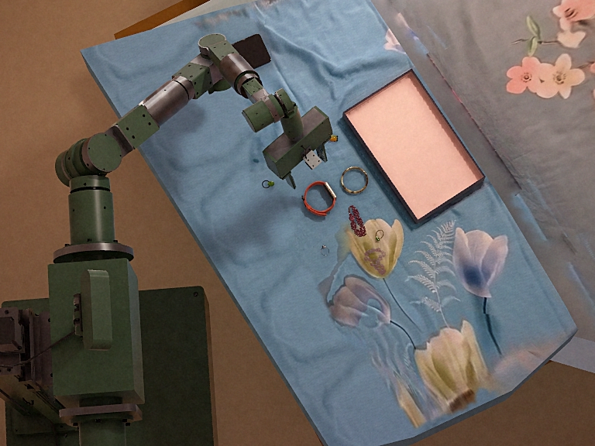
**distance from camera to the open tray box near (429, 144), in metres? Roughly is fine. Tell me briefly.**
Looks like 4.2 m.

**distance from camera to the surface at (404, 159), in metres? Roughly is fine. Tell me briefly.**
Looks like 4.2 m.

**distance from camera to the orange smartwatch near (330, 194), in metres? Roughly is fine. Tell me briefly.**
Looks like 4.1 m.

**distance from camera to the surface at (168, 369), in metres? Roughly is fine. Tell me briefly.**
Looks like 4.5 m.

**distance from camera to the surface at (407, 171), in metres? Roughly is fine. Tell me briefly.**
Looks like 4.1 m.

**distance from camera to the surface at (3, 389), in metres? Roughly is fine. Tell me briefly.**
Looks like 4.1 m.

